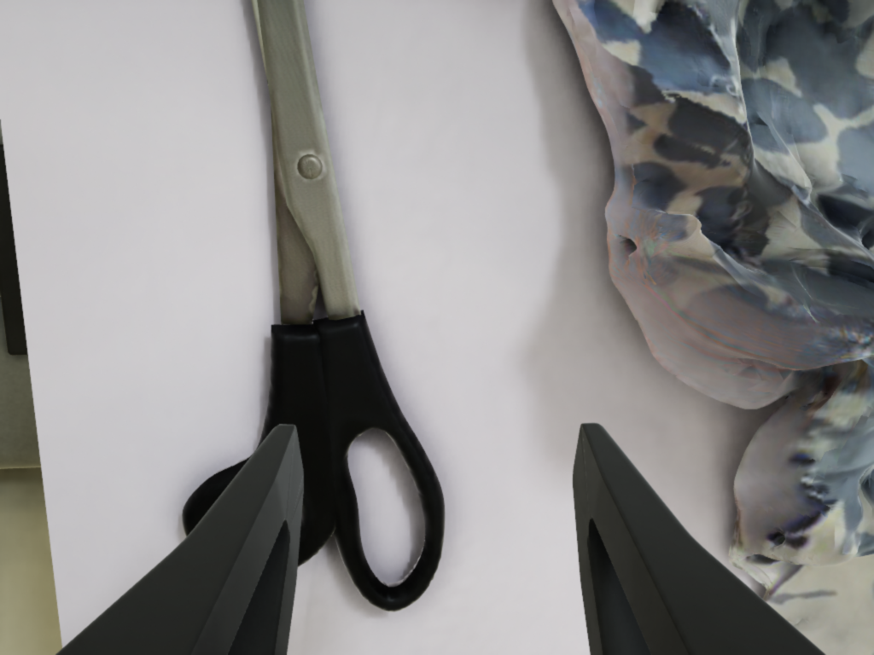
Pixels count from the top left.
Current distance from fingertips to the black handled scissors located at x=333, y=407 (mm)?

The fingertips are 84mm from the black handled scissors located at x=333, y=407.

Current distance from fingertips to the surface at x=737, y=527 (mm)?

The fingertips are 157mm from the surface at x=737, y=527.

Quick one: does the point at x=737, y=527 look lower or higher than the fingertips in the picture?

In the picture, the point at x=737, y=527 appears lower than the fingertips.

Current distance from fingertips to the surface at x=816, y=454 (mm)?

The fingertips are 114mm from the surface at x=816, y=454.

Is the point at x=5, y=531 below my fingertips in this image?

Yes.

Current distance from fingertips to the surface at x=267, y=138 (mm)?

The fingertips are 102mm from the surface at x=267, y=138.

